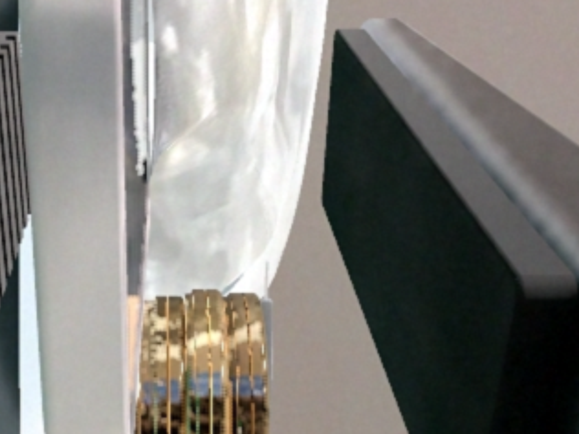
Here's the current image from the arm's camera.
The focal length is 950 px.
pre-approach end effector alignment for the spot at (87, 312) (cm) = 1.2 to the left; 2.9 down
fingers to the spot at (299, 108) forward along the gripper's pointing direction (cm) = 21.4
approach-axis distance from fingertips to the spot at (66, 103) (cm) = 1.3
side offset from the fingertips to the spot at (66, 103) (cm) = 1.4 to the left
the spot at (87, 312) offset from the fingertips along pointing direction (cm) = 0.9
L/R of the spot at (299, 108) w.r.t. gripper = right
